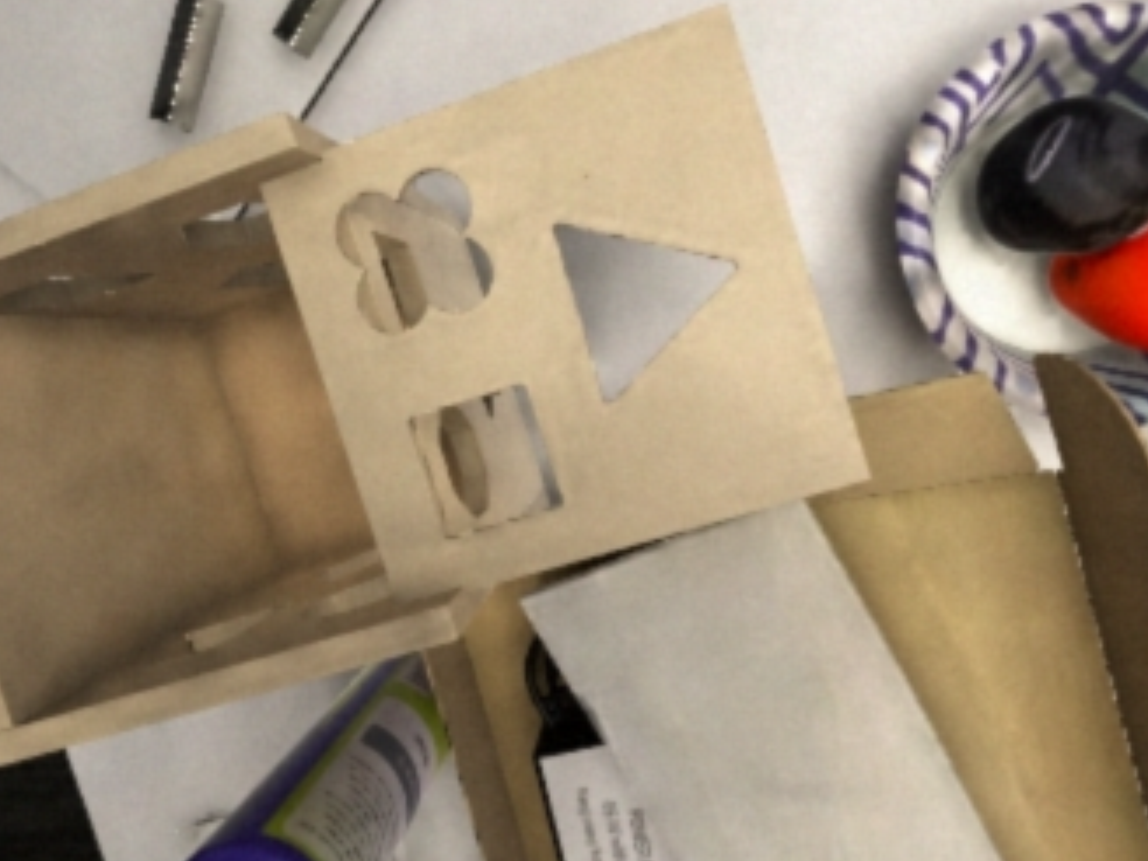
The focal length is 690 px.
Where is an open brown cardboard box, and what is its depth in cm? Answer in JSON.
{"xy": [960, 460], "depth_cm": 21.8}
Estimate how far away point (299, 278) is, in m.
0.189
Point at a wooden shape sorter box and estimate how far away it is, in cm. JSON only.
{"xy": [264, 432], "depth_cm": 32.3}
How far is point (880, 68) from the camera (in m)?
0.292
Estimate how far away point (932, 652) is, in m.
0.235
